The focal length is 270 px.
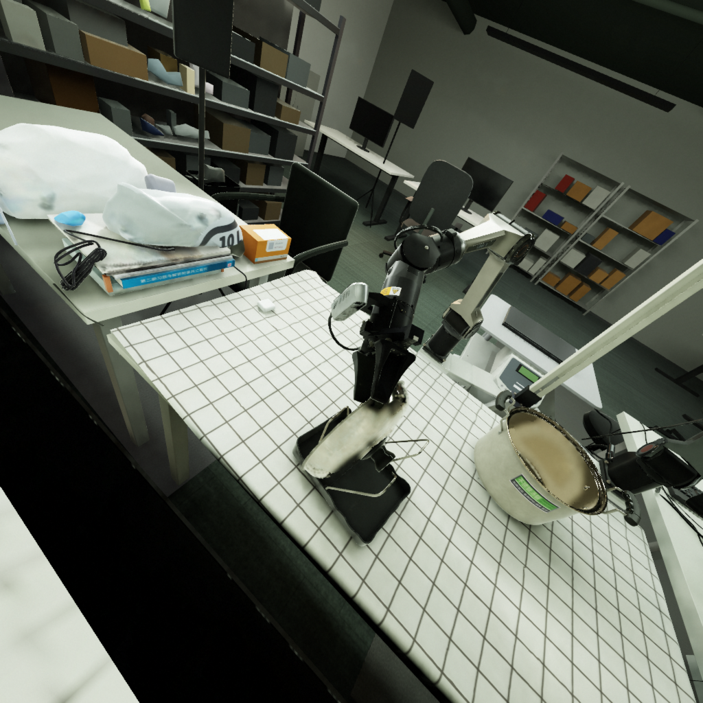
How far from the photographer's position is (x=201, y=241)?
0.666 meters

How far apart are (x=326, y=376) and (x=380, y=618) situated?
42.4 centimetres

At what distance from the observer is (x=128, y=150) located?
1073 millimetres

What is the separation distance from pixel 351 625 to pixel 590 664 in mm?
761

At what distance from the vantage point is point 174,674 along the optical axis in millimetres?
732

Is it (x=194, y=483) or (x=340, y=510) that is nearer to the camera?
(x=340, y=510)

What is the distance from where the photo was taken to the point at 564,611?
481mm

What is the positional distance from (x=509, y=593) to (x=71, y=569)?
1.149 meters

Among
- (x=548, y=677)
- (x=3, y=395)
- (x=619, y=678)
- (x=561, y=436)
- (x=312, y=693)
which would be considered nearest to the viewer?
(x=548, y=677)

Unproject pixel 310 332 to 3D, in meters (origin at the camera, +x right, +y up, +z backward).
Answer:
(-0.110, 0.051, -0.735)

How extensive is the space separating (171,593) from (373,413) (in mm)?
990

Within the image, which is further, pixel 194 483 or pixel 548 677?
pixel 194 483

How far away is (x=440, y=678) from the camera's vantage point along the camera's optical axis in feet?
1.180

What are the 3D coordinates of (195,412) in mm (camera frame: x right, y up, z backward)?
(-273, -107, -475)

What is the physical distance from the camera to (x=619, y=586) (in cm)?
55.5

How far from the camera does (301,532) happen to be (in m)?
0.412

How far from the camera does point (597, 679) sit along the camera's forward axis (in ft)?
1.406
